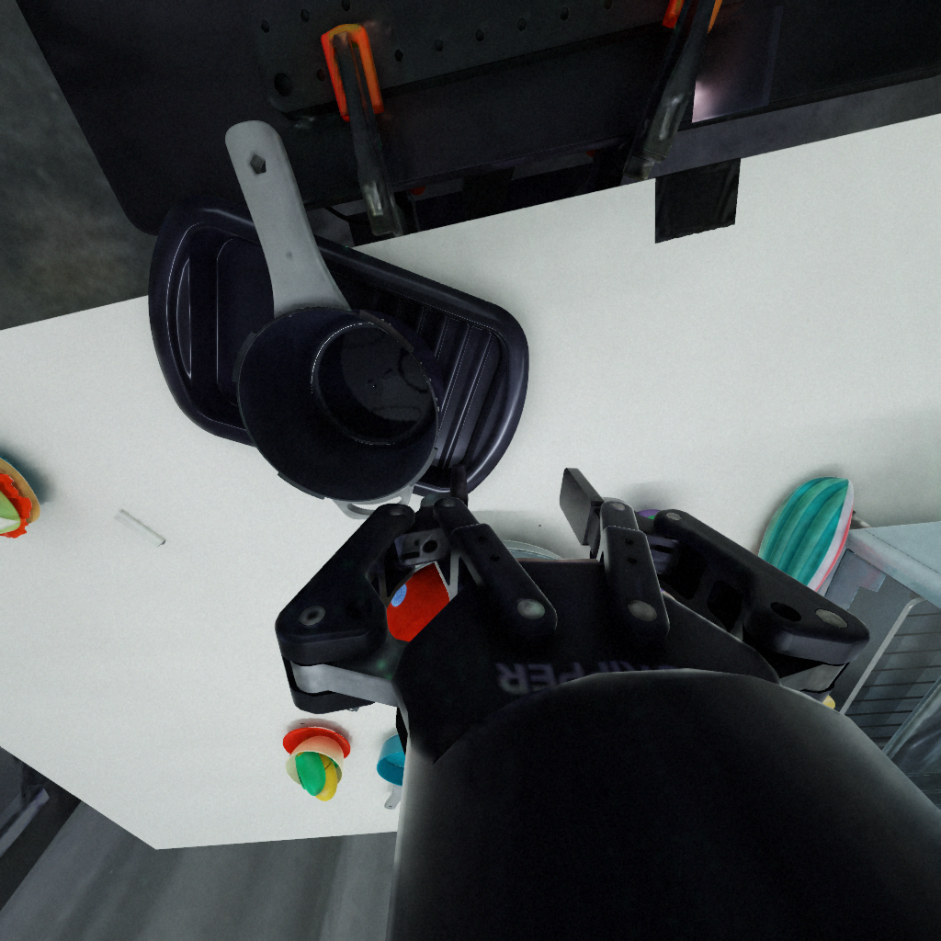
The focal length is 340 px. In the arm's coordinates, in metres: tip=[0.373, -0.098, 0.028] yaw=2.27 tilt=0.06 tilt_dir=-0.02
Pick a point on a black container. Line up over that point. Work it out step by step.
Black container: at (323, 379)
Going straight down, the gripper lands at: (500, 426)
Gap right in the image ~ -0.137 m
Gap up in the image ~ 0.024 m
Image right, in the arm's axes = (cos(yaw), sin(yaw)) = (cos(2.27), sin(2.27)) = (-0.644, 0.765)
Image up, in the arm's axes = (-sin(yaw), cos(yaw)) = (-0.765, -0.644)
Move = gap right * image right + gap up * image up = -0.137 * (-0.644, 0.765) + 0.024 * (-0.765, -0.644) = (0.070, -0.120) m
Goal = tip + move = (0.373, -0.098) + (0.070, -0.120) = (0.443, -0.218) m
Length of the move = sqrt(0.070**2 + (-0.120)**2) = 0.139 m
Lined up before the move (within 0.02 m)? 0.139 >= 0.02, so no
